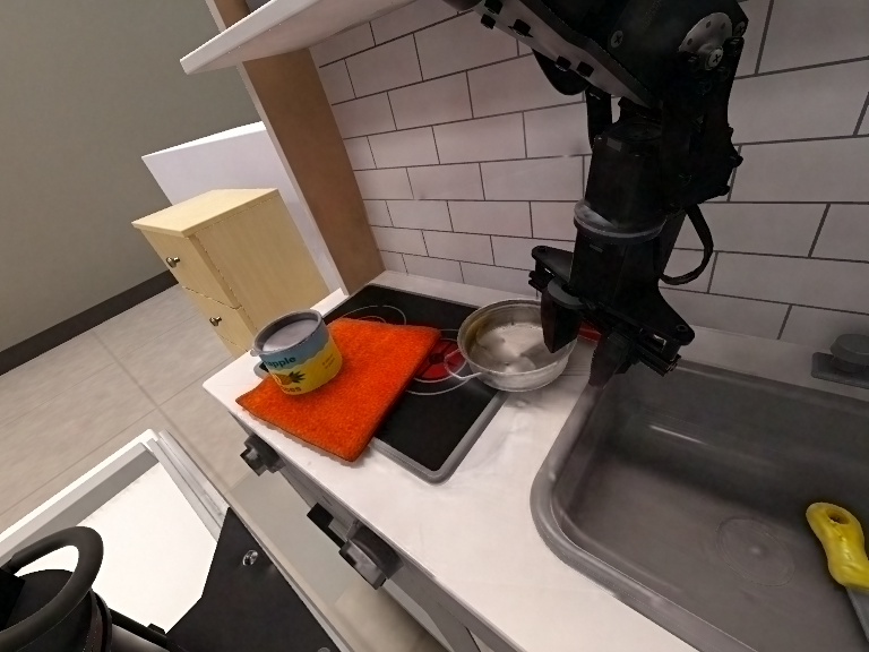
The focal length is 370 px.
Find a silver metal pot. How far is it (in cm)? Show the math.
Position in the image: (497, 327)
Opposite edges: (459, 330), (567, 356)
Span in pixels = √((567 - 459)² + (356 - 330)²) = 111 px
True span ≈ 9.7 cm
Distance = focal length · true span / span in pixels = 370 · 9.7 / 111 = 32.3 cm
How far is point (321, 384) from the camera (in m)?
0.339
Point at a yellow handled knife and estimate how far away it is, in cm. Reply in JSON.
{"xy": [852, 568], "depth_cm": 19.2}
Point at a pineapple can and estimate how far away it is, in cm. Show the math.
Position in the image: (310, 370)
Opposite edges: (274, 379), (335, 346)
Span in pixels = √((335 - 274)² + (379 - 346)²) = 69 px
True span ≈ 6.1 cm
Distance = focal length · true span / span in pixels = 370 · 6.1 / 69 = 32.7 cm
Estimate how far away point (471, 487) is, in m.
0.247
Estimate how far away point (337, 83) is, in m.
0.410
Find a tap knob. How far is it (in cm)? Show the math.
Position in the image: (845, 354)
Opposite edges: (849, 332), (849, 373)
Span in pixels = 373 - 332 = 41 px
True span ≈ 2.7 cm
Distance = focal length · true span / span in pixels = 370 · 2.7 / 41 = 24.4 cm
